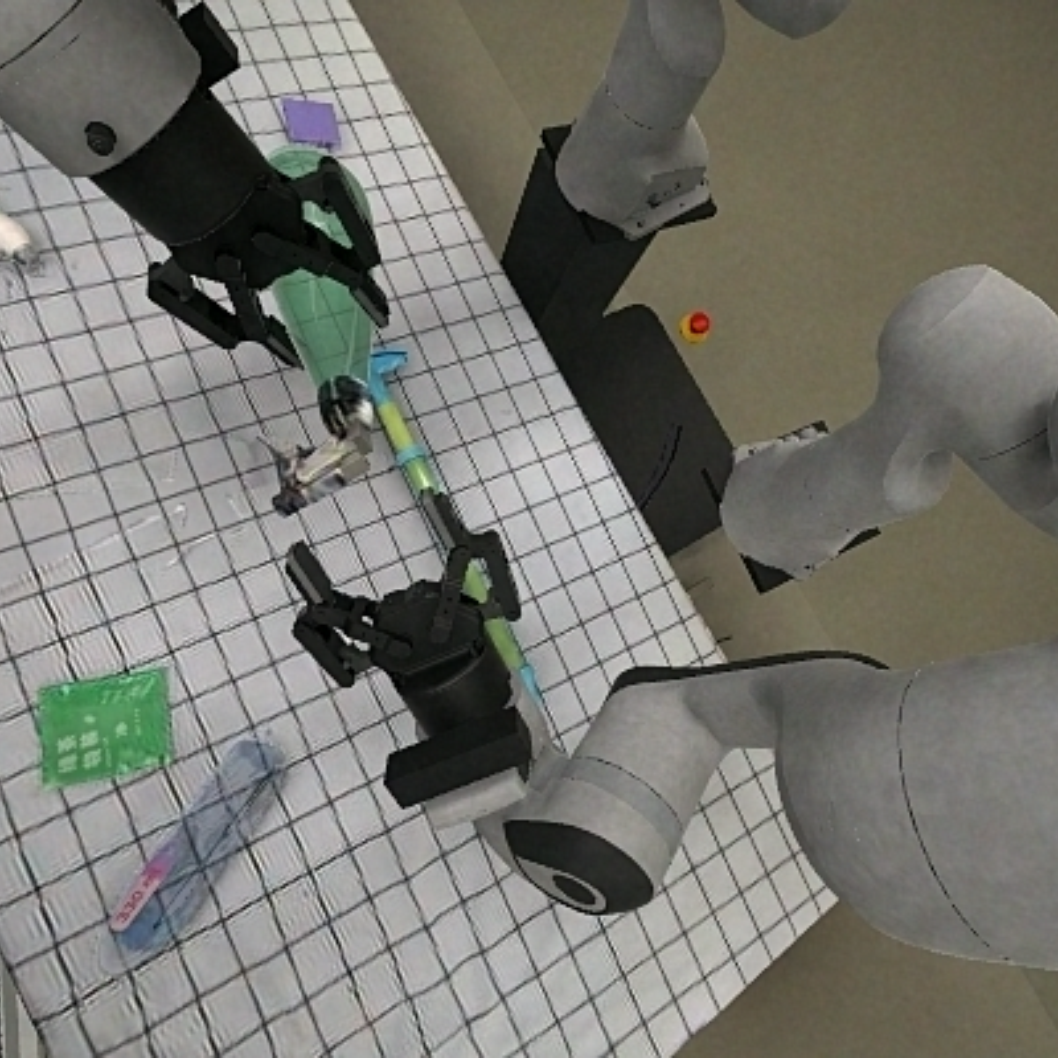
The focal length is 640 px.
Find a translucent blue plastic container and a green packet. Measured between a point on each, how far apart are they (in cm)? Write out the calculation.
Translucent blue plastic container: pixel (244, 789), depth ~ 57.9 cm
Green packet: pixel (78, 739), depth ~ 56.2 cm
Offset across the image ~ 14.8 cm
Depth offset = 57.9 - 56.2 = 1.7 cm
Straight-line distance = sqrt(offset across the image**2 + depth offset**2) = sqrt(14.8**2 + 1.7**2) = 14.9 cm
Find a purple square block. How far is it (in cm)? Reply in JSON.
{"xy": [316, 128], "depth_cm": 75.3}
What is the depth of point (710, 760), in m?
0.465
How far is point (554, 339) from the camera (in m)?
1.136
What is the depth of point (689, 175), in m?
0.836
